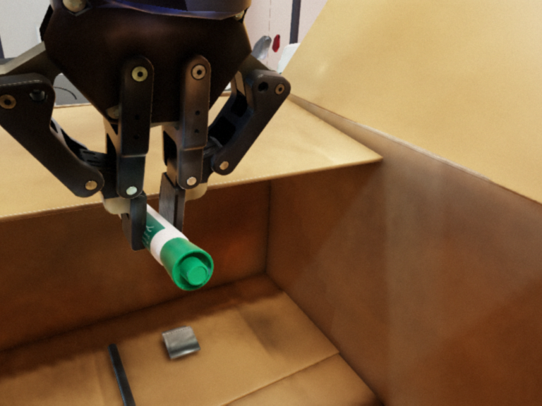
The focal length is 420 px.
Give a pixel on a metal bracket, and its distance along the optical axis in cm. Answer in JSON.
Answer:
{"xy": [179, 341], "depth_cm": 44.7}

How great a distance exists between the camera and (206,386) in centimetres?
41.4

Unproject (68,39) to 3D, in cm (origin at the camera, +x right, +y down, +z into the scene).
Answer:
(-7.2, -5.8, 14.9)

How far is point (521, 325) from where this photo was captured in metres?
0.27

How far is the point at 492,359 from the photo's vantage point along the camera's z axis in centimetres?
29.2

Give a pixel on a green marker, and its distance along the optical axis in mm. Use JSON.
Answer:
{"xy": [159, 233], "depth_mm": 206}

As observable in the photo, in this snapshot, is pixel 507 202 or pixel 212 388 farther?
pixel 212 388

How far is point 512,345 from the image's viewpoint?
276 mm

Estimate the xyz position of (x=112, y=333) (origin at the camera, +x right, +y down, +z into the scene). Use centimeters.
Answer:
(-17.7, 14.7, 46.9)

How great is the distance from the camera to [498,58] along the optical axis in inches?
11.60

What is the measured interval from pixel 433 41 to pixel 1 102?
1.022 feet

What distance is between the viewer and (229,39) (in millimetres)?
180

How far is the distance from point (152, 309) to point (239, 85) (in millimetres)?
376

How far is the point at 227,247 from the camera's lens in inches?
21.15

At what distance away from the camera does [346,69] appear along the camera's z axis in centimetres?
39.8

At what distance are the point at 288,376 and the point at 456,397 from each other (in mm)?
169

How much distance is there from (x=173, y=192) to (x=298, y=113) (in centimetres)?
23.3

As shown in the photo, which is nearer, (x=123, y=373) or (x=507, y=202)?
(x=507, y=202)

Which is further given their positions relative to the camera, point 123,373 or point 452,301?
point 123,373
